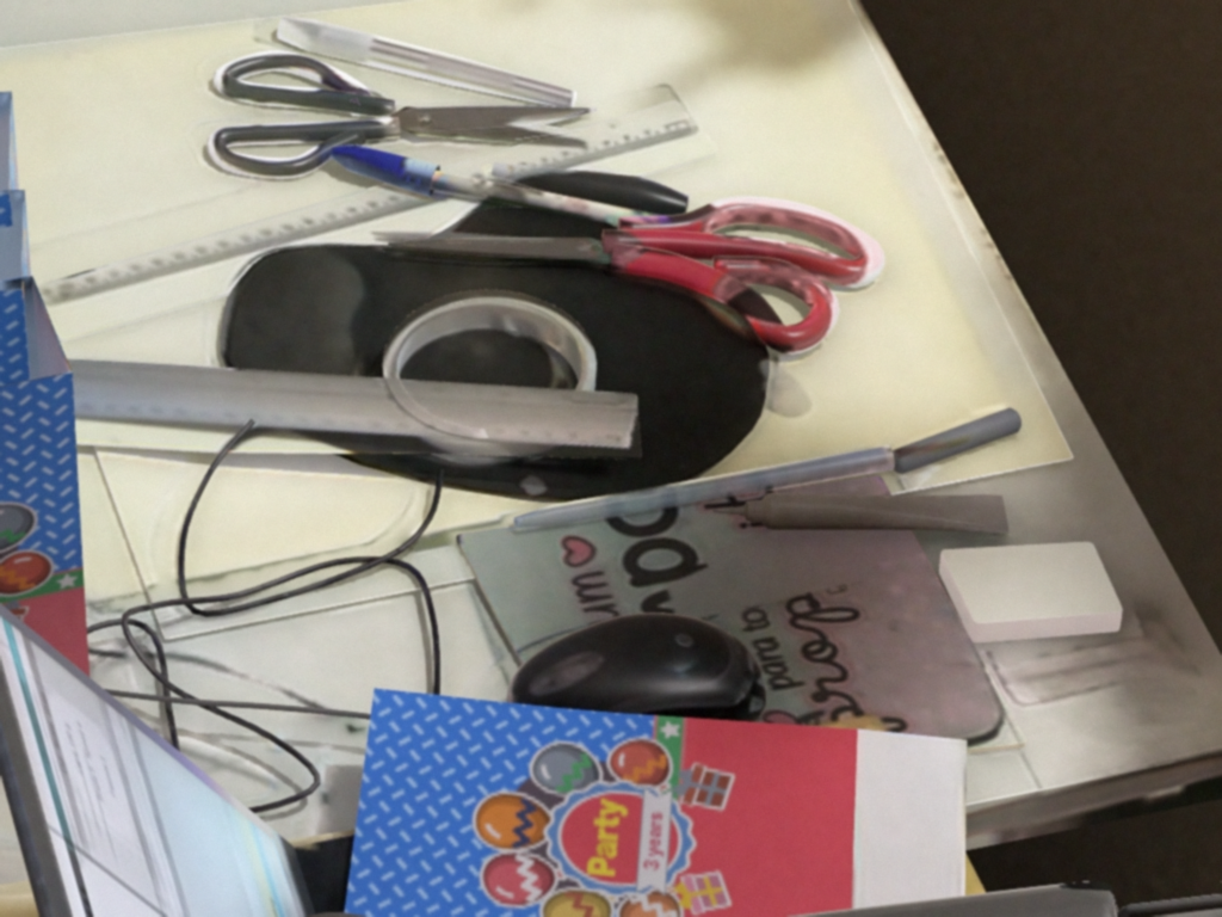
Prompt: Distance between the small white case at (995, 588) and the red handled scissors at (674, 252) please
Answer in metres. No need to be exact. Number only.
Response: 0.2

